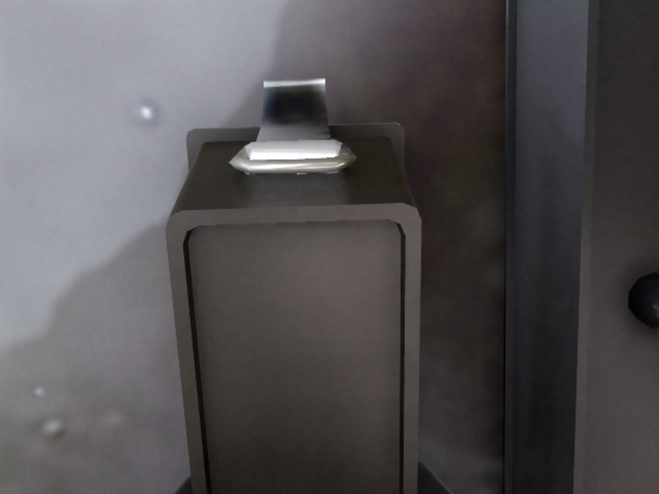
What's the z-distance of the dark rectangular metal tray near (338,290) from the camera? A rough figure will do. Reply in plain English. Answer: Close to 8 centimetres.
camera to the spot at (361,213) distance pls
A rough figure will do. Reply in plain English. Answer: That's 7 centimetres.
what depth is the spot at (239,95) at
A rough figure will do. Reply in plain English. Answer: 14 centimetres.
Report the point-to-point distance between the spot at (85,474) and the dark rectangular metal tray near (338,290). A rough figure will do. Reply in plain English. Answer: It comes to 11 centimetres.
How far does the spot at (361,213) sit from the spot at (92,442)? A rough figure will do. Reply in plain English. Answer: About 11 centimetres, straight-line.
Can you see whether the spot at (85,474) or the spot at (277,305) is farther from the camera? Reply in plain English. Answer: The spot at (85,474) is more distant.
Distance from camera to the spot at (269,421): does it exceed 3 centimetres? Write 1 for yes and 0 for no. Answer: 1
what is distance of the spot at (127,419) to the camera
A rough figure will do. Reply in plain English. Answer: Looks like 16 centimetres.
